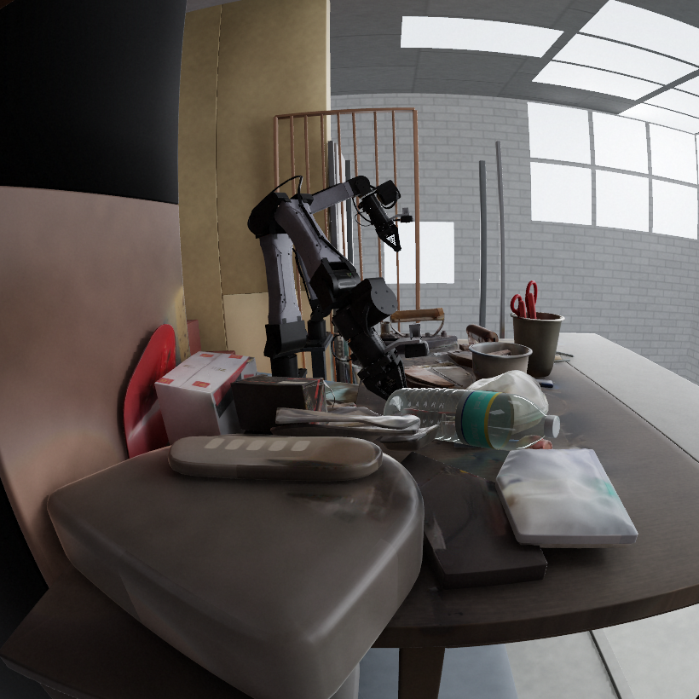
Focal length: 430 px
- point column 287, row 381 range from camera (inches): 24.7
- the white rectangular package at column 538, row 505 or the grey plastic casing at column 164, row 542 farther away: white rectangular package
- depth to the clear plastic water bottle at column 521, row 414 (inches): 20.7
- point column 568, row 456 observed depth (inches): 20.2
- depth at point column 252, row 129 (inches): 83.5
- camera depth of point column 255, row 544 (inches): 12.1
